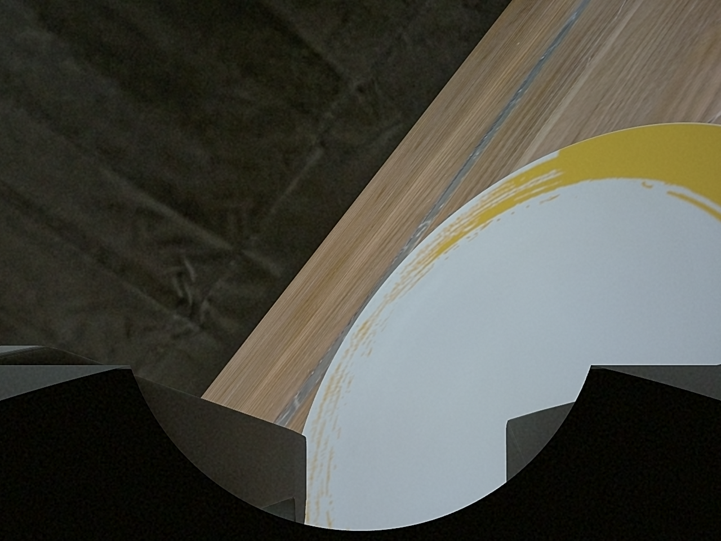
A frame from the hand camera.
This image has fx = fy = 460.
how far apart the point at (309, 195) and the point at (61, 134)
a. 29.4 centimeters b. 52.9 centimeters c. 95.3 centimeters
a. 29.4 centimeters
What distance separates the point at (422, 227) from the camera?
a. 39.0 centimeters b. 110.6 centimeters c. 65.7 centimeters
a. 39.0 centimeters
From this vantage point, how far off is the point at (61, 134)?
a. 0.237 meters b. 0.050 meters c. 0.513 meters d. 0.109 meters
c. 0.513 meters
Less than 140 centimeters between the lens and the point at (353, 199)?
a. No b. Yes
b. Yes
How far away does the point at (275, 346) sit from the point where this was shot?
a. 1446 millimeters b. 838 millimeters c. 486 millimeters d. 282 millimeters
c. 486 millimeters
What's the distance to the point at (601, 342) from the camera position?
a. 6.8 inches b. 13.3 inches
a. 6.8 inches
